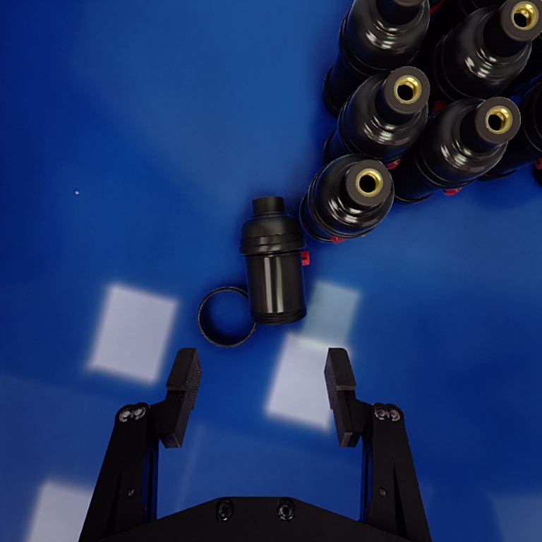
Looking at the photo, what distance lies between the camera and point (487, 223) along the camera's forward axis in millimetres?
185

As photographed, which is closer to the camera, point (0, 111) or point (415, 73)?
point (415, 73)

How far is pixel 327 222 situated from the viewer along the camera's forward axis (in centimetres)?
12.9

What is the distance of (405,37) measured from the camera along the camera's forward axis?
118mm

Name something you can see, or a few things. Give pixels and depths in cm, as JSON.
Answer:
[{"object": "black ring", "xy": [200, 317], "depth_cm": 17.5}, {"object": "black lamp holder", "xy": [374, 121], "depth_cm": 11.8}]

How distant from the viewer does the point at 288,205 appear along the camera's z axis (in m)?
0.181

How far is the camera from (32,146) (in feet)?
0.579

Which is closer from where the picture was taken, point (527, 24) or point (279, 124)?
point (527, 24)

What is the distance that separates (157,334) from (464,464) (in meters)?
0.240

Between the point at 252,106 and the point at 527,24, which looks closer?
the point at 527,24

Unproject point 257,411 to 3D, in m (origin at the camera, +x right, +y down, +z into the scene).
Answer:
(-0.010, 0.099, 0.187)

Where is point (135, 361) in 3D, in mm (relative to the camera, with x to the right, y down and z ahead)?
(-95, 63, 184)

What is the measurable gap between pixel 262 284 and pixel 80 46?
0.655ft

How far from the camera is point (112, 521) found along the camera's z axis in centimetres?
8.1

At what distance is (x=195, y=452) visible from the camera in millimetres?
187

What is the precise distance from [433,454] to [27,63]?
0.388 m

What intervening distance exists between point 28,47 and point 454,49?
0.254 meters

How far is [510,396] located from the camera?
190 millimetres
